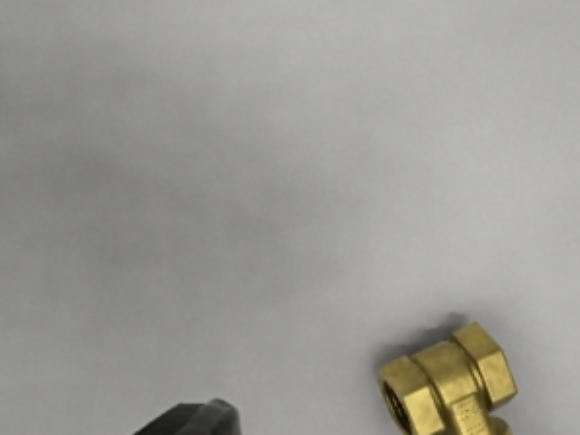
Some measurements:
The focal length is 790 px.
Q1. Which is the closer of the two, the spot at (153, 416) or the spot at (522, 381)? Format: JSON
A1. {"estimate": "spot at (153, 416)"}

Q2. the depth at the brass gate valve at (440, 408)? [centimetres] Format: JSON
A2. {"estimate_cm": 20.5}

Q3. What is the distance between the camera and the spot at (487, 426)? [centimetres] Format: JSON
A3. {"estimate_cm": 20.5}

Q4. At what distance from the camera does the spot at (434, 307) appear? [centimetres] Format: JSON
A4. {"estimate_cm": 22.5}

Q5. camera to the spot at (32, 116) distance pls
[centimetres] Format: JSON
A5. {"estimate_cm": 18.4}

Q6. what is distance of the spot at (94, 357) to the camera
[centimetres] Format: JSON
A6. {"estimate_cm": 20.0}

